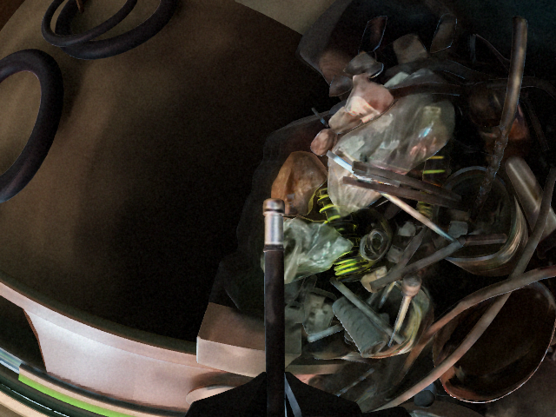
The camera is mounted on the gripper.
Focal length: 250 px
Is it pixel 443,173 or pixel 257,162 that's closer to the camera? pixel 443,173
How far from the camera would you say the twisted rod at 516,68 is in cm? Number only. 11.7
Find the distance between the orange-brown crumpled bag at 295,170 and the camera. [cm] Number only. 43.5
